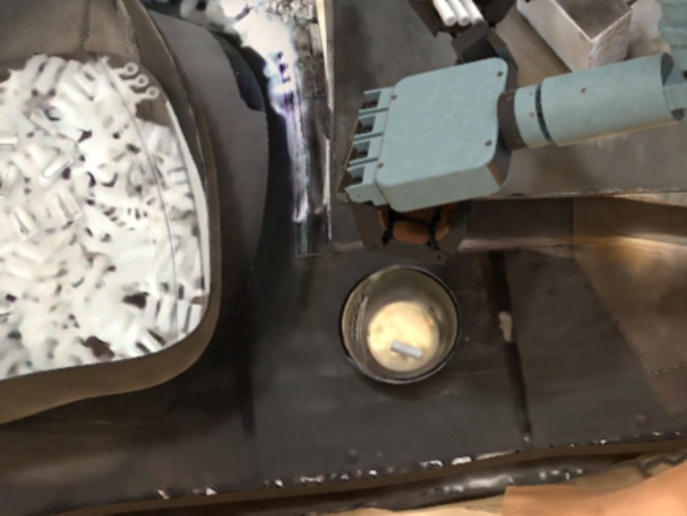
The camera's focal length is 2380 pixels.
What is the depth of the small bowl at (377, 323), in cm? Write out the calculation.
Actual size ≈ 10.1 cm
Edges: (356, 368), (441, 282)
Apparent size = √((441 - 356)² + (368 - 282)²) = 121 px
Distance from the camera = focal length · actual size / apparent size = 2380 · 10.1 / 121 = 198.7 cm
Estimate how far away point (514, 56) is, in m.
1.985
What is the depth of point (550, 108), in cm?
161.7
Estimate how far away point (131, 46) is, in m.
2.034
